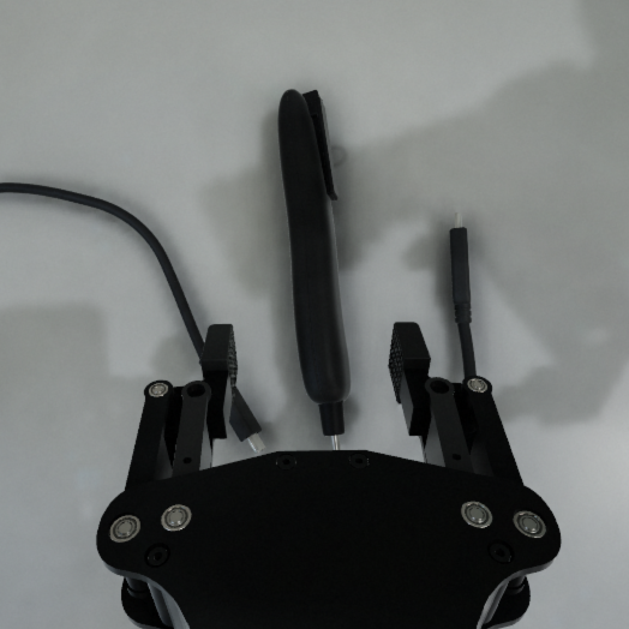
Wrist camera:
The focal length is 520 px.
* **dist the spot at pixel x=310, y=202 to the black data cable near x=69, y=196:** 11 cm
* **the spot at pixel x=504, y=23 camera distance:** 24 cm
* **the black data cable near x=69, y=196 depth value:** 22 cm
